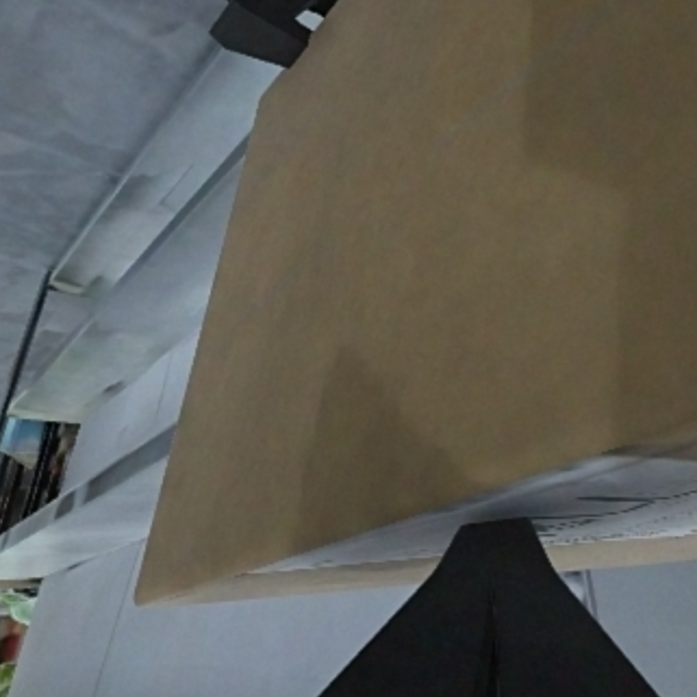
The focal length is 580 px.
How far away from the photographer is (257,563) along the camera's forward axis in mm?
114

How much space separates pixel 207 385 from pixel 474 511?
101 mm

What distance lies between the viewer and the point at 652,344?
0.050 metres

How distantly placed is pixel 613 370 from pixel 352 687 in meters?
0.037

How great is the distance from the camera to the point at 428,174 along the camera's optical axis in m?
0.096

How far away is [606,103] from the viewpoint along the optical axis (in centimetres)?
6.2

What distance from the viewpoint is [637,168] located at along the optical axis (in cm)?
5.5

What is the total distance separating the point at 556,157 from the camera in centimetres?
6.8

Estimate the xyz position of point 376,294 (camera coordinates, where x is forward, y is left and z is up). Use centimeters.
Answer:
(10.1, -0.5, 1.0)

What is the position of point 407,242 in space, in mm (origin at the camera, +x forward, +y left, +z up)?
(96, -10, 18)

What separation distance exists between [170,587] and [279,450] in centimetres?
4.7

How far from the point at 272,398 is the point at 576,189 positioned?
8.0 centimetres

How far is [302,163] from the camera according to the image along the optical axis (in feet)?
0.512

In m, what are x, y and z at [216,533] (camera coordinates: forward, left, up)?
(0.131, 0.023, -0.034)

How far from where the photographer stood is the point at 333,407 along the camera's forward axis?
0.338 ft

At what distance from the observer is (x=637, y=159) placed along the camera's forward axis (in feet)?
0.183

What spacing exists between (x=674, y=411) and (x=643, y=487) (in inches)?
1.32
